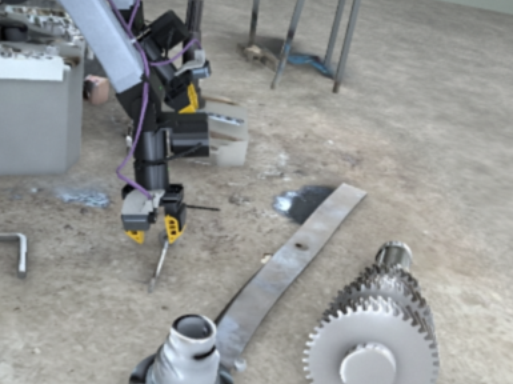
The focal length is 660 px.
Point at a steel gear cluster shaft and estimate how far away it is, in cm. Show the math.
Location: (359, 338)
Edge pixels: (302, 360), (432, 315)
Size in the image = √((432 − 302)² + (360 − 315)²) = 138 px
Real size ≈ 19.0 cm
Depth = focal length × real size ÷ size in the image = 660 × 19.0 ÷ 138 = 90.9 cm
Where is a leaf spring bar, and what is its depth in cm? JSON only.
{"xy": [228, 326], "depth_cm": 98.6}
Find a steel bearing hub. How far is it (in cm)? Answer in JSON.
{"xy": [189, 374], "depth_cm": 77.8}
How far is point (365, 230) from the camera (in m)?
1.371
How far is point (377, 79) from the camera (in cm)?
241.1
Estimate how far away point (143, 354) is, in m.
0.926
